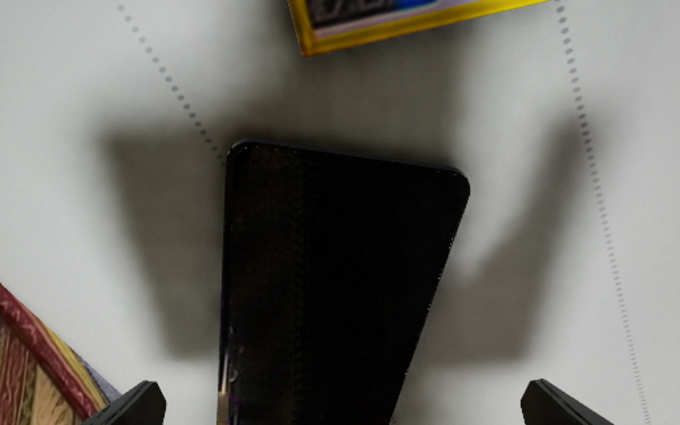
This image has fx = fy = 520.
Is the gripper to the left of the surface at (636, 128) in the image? yes
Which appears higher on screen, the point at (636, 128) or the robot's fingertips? In the photo, the point at (636, 128) appears higher than the robot's fingertips.
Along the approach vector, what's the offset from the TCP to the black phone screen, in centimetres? Still 5.0 centimetres.
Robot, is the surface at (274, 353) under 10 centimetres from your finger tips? yes
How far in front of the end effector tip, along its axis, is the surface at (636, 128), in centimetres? Approx. 6.1 centimetres.
